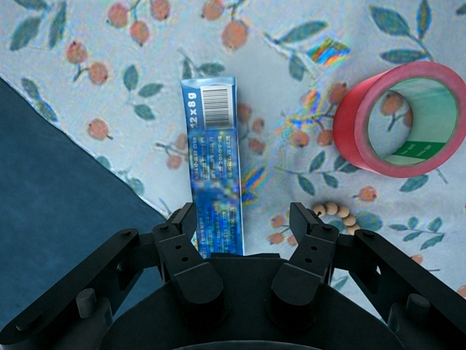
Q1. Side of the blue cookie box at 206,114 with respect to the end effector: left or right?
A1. My answer: left.

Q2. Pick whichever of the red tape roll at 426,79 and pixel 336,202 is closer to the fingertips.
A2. Pixel 336,202 is the nearer one.

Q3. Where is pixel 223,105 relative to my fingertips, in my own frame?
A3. 0.7 inches left, 3.4 inches up and 1.4 inches forward in the hand's frame.

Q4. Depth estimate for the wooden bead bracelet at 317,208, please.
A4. It's 8.9 inches away.

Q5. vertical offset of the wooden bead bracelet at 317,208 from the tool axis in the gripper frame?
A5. The up/down move of the end effector in its own frame that lines it up with the wooden bead bracelet at 317,208 is 1.1 inches down.

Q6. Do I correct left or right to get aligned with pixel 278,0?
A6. Right.

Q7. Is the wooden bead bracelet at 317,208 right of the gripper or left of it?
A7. Right for the wooden bead bracelet at 317,208.

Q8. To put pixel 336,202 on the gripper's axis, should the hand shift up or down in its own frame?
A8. In the end effector's frame, pointing straight at pixel 336,202 requires the gripper to move down.

